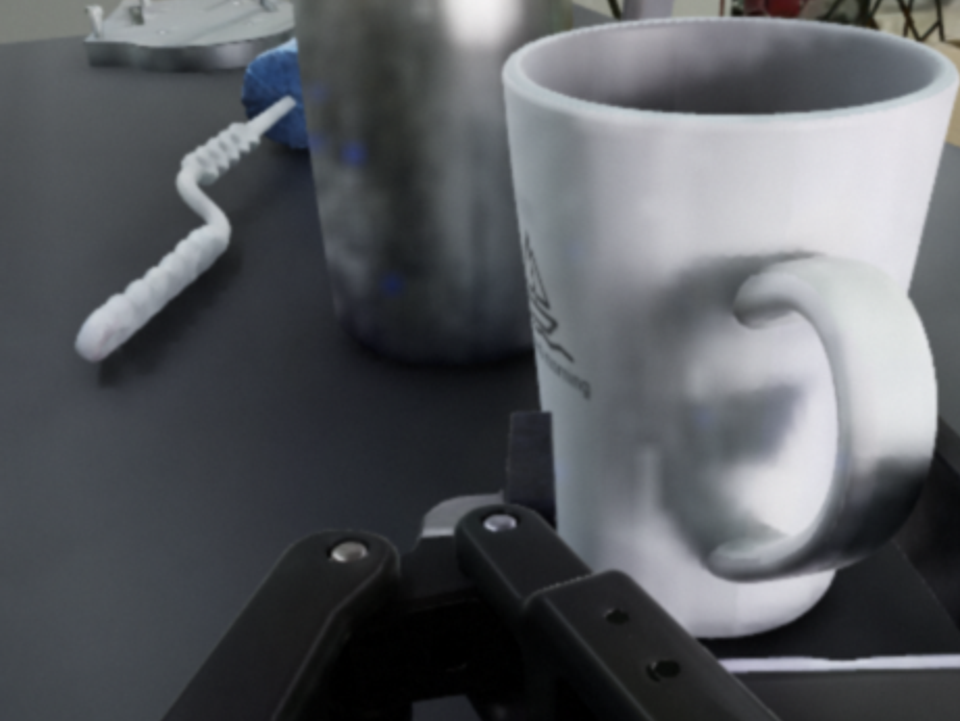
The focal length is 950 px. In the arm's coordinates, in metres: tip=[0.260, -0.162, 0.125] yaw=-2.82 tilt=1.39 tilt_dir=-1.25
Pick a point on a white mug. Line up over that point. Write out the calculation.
White mug: at (671, 386)
Going straight down, the gripper lands at: (689, 701)
Error right in the picture ≈ -0.005 m
Error up in the picture ≈ 0.013 m
Picture right, in the arm's axes = (cos(yaw), sin(yaw)) = (cos(-2.82), sin(-2.82)) = (-0.949, -0.316)
Picture up, in the arm's axes = (-sin(yaw), cos(yaw)) = (0.316, -0.949)
Move = error right * picture right + error up * picture up = -0.005 * (-0.949, -0.316) + 0.013 * (0.316, -0.949) = (0.009, -0.011) m
New position = tip + move = (0.260, -0.162) + (0.009, -0.011) = (0.269, -0.173) m
Distance to move = sqrt(0.009^2 + (-0.011)^2) = 0.014 m
Lined up before the move (within 0.02 m)? 0.014 < 0.02, so yes
